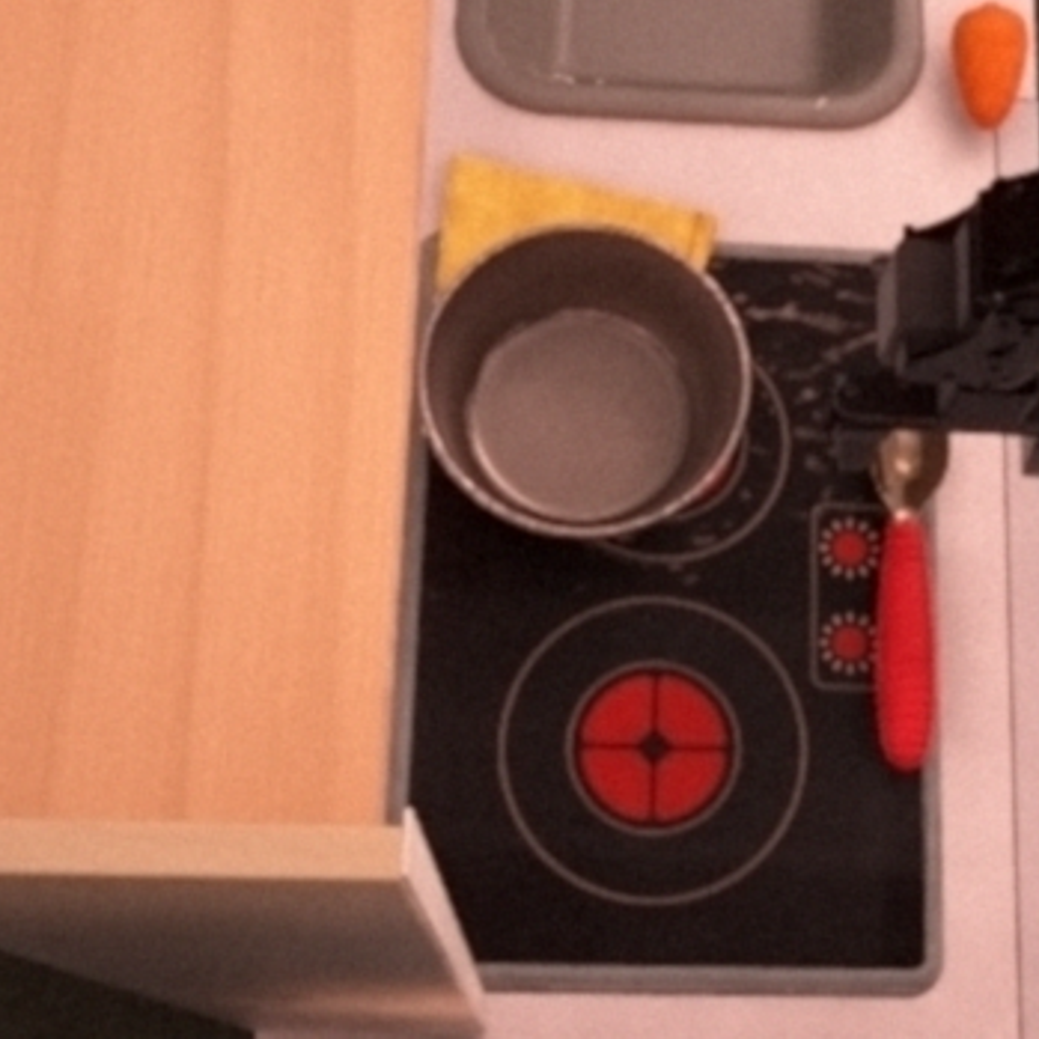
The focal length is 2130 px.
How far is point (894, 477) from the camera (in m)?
0.807
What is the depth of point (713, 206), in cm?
84.4
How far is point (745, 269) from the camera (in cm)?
83.2
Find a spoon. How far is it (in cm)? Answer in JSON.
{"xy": [903, 686], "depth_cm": 77.2}
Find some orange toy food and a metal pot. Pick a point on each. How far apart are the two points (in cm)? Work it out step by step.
Orange toy food: at (980, 84), depth ≈ 84.5 cm
Metal pot: at (549, 397), depth ≈ 79.9 cm
Difference across the image ≈ 20.8 cm
Depth difference = 84.5 - 79.9 = 4.6 cm
Total distance = √(difference across the image² + depth difference²) = √(20.8² + 4.6²) = 21.3 cm
